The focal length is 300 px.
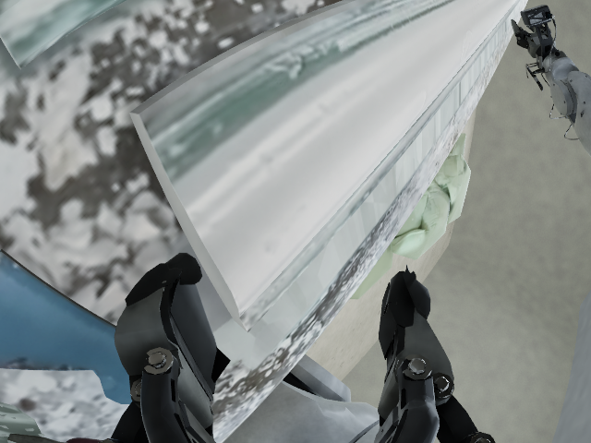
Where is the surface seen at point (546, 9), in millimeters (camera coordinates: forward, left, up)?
(353, -510, 431)

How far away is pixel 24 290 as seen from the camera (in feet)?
0.243

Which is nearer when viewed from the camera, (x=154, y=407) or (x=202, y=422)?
(x=154, y=407)

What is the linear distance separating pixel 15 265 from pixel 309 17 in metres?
0.153

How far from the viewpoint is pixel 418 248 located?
1.807m

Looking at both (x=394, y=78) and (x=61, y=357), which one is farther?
(x=394, y=78)

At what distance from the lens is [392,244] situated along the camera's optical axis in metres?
1.745

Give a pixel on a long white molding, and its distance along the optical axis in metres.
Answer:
(270, 188), 0.122 metres

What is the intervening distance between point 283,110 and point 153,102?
0.053m

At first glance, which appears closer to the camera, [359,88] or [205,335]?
[205,335]

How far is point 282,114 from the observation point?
0.384 ft

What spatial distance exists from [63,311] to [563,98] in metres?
0.749

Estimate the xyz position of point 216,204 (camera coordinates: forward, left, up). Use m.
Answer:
(0.107, 0.029, 0.006)

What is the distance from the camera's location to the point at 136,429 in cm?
6.6

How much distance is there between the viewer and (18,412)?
0.073 meters

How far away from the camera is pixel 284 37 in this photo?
0.354ft

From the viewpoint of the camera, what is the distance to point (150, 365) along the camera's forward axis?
67 millimetres

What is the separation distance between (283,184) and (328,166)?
0.028 meters
